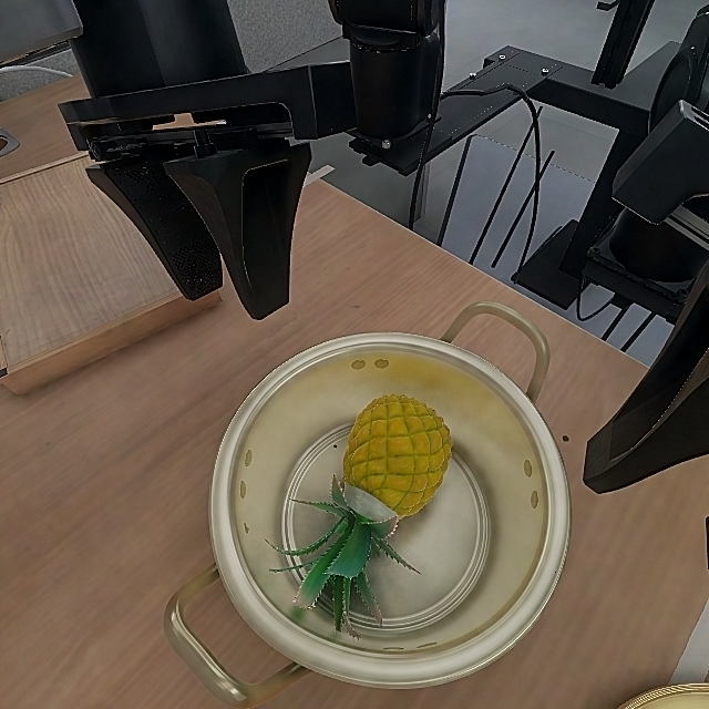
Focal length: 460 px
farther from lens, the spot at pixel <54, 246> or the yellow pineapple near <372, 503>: the spot at pixel <54, 246>
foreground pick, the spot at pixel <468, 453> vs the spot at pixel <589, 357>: the spot at pixel <468, 453>
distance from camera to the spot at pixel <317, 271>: 15 inches
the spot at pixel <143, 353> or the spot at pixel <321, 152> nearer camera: the spot at pixel <143, 353>
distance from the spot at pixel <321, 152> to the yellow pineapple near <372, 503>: 40 inches
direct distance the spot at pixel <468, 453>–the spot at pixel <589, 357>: 5 inches
